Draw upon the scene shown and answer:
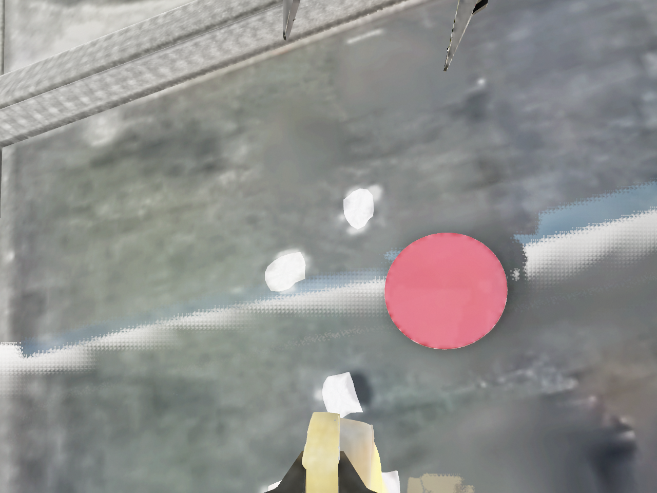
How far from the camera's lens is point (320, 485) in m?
0.174

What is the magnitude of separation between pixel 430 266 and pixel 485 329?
0.063 metres

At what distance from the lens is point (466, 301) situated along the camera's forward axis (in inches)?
18.73

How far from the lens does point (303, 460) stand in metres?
0.181

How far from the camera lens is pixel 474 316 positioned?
0.470 metres

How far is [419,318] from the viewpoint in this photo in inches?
18.92

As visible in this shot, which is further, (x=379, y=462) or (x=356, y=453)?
(x=379, y=462)

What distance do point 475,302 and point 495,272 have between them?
0.027 meters

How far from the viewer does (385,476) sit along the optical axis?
0.380m

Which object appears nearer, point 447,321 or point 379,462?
point 379,462

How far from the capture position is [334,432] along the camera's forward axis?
0.600 ft

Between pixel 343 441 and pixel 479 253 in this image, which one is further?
pixel 479 253

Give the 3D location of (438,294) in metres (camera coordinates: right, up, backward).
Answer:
(0.081, -0.036, -0.484)

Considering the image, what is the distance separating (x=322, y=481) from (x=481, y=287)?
12.78 inches

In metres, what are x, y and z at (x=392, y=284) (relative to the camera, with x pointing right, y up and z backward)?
(0.049, -0.029, -0.496)

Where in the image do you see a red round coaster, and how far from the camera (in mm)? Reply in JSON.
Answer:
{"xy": [421, 284], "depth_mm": 490}

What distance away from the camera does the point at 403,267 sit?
1.637 feet
